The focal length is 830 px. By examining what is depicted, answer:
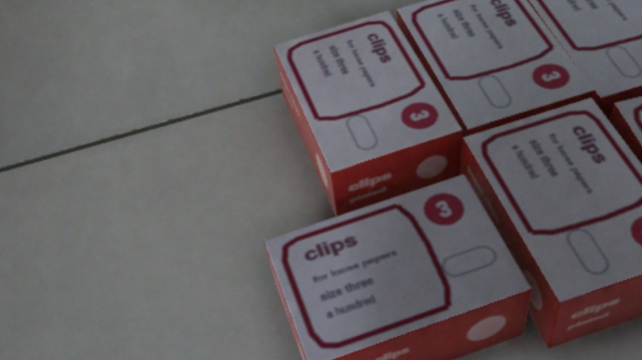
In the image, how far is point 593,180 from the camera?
20.6cm

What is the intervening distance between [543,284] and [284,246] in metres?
0.063

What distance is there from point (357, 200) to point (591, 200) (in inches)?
2.47

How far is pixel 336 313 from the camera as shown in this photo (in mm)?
191

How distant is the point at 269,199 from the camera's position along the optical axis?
24.3 centimetres

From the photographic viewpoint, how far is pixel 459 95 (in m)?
0.230

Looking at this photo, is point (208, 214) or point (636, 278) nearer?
point (636, 278)

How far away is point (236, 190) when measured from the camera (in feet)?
0.809

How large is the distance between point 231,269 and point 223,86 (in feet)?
0.239

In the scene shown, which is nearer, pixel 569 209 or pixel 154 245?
pixel 569 209

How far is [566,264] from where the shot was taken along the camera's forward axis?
0.192 m

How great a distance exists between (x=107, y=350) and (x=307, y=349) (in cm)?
6.2

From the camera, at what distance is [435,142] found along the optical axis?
0.729 ft

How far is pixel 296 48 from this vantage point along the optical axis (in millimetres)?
249

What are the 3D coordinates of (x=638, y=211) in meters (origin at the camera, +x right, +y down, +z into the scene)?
(0.077, 0.008, 0.199)

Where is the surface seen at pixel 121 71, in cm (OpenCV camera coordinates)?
(-6.9, -3.7, 28.6)

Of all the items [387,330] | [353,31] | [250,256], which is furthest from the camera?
[353,31]
